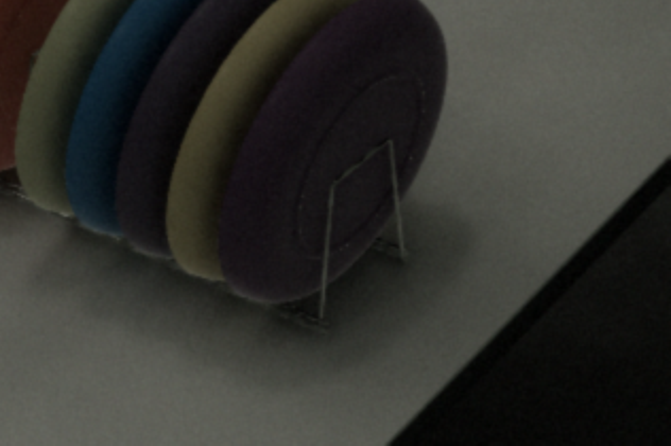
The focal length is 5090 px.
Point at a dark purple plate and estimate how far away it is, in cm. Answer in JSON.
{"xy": [332, 111], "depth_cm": 283.5}
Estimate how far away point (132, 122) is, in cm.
286.0
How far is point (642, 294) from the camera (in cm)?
412.9
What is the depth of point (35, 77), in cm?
289.5
